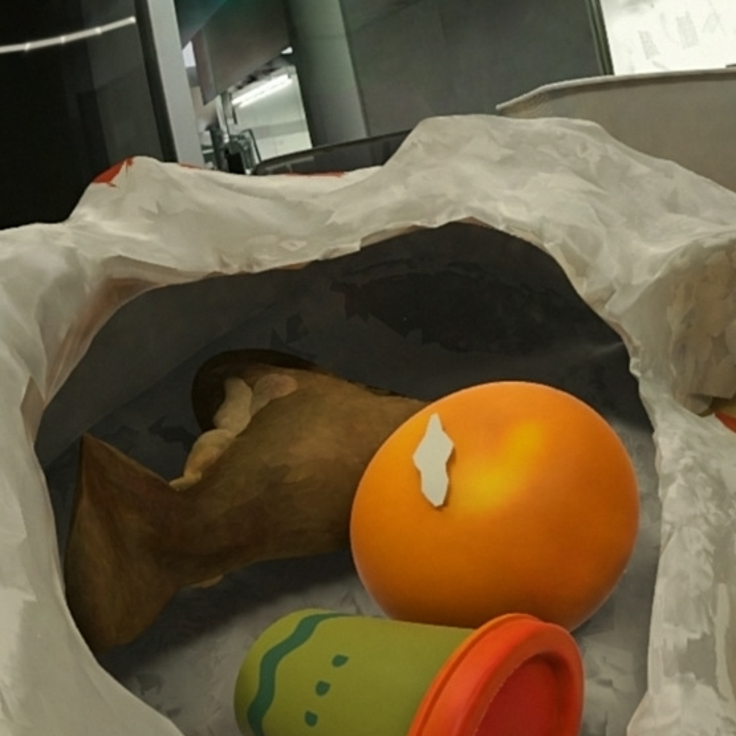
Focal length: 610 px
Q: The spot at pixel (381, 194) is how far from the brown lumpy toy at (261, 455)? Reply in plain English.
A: Roughly 111 mm.
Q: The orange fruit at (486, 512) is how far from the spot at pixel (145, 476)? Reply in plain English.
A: Roughly 80 mm.
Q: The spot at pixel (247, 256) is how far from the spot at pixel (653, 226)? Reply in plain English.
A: Roughly 166 mm.
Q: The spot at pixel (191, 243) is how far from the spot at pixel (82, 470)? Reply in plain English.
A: Roughly 85 mm.
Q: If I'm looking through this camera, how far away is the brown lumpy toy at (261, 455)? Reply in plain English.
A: Depth: 168 mm.
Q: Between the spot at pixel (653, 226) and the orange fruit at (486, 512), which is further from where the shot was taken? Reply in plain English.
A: It would be the spot at pixel (653, 226).
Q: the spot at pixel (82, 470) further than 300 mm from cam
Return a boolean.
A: False
